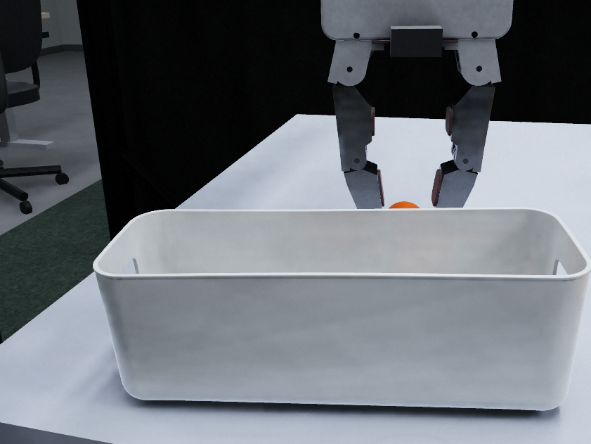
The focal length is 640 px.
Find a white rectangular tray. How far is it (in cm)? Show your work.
Pixel: (351, 335)
Edges: (101, 297), (583, 310)
Size in the image = √((583 − 101)² + (310 − 297)²) = 482 px
Real size ≈ 26.2 cm
Depth = focal length × real size / size in the image = 640 × 26.2 / 482 = 34.8 cm
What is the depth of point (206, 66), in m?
2.001
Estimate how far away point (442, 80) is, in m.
1.889
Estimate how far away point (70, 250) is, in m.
2.262
